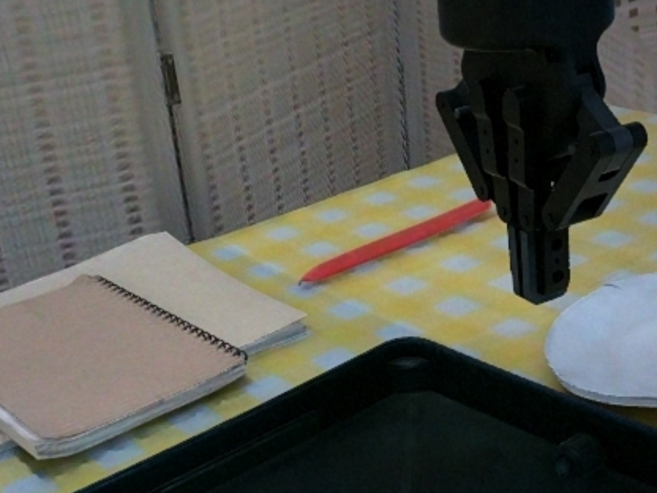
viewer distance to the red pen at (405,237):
903 mm
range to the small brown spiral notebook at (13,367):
731 mm
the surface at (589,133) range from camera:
464 mm
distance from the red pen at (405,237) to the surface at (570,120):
437 mm
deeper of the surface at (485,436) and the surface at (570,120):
the surface at (485,436)
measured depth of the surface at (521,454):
602 mm
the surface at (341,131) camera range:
1365 mm
